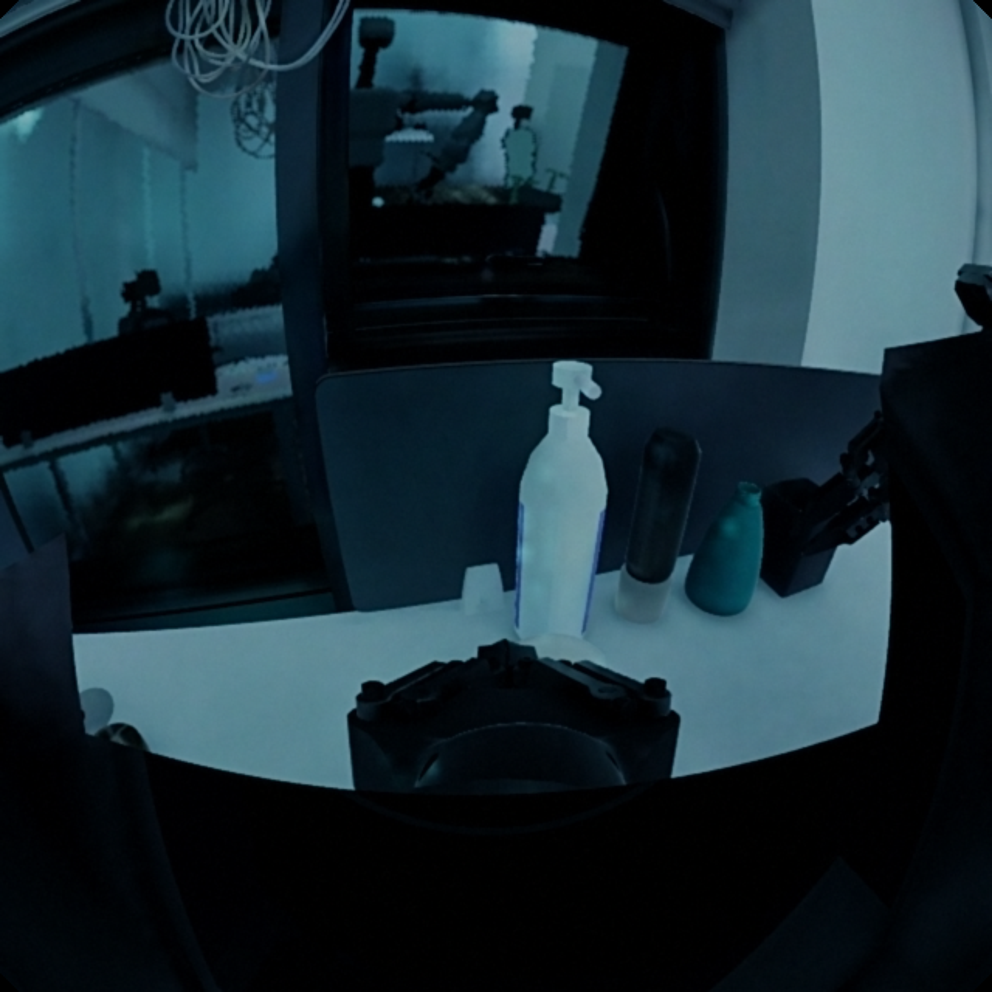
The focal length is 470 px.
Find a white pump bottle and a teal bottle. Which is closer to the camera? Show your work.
White pump bottle: pixel (558, 585), depth ≈ 38.8 cm
Teal bottle: pixel (733, 577), depth ≈ 44.0 cm
Comparison: 38.8 < 44.0
Answer: white pump bottle
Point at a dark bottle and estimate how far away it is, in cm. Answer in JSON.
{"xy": [662, 506], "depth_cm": 39.6}
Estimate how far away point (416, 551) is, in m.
0.433
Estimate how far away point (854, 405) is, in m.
0.511
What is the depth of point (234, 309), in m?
0.705
